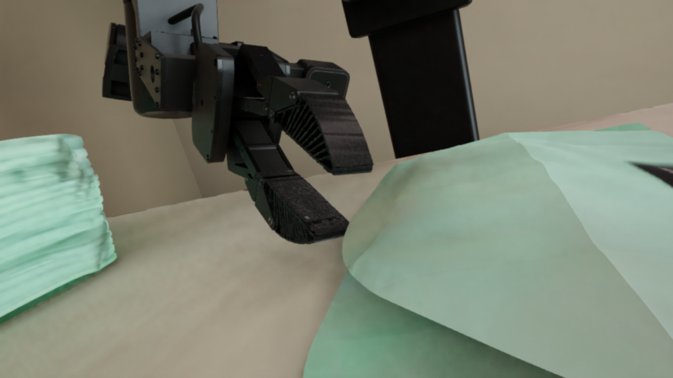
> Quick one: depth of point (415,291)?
Approx. 0.135 m.
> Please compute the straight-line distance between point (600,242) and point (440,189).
Approx. 0.087 m.
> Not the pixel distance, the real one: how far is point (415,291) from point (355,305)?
Approx. 0.053 m.
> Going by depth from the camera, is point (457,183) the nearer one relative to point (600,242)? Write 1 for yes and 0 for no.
0
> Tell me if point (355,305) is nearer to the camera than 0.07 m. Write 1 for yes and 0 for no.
0
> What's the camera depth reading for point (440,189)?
Approx. 0.207 m.
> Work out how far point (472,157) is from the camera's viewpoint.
Approx. 0.272 m.
